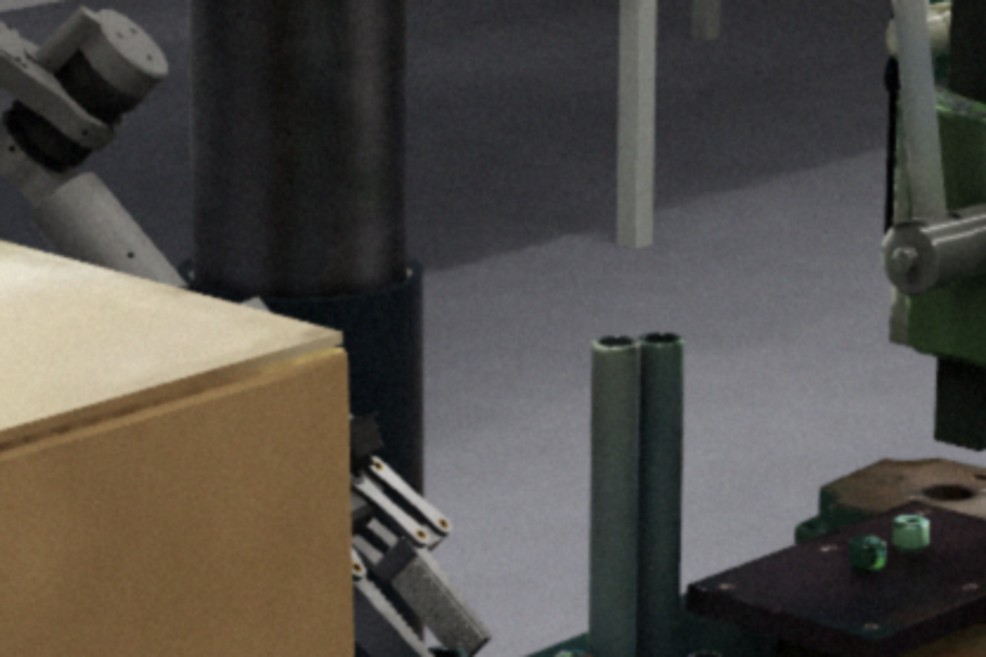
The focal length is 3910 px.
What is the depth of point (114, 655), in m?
1.248
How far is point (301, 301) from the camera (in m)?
2.371
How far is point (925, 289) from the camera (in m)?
1.838
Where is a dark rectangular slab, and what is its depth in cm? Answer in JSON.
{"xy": [854, 622], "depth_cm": 194.2}
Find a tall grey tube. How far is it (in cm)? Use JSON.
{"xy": [623, 376], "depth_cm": 193.9}
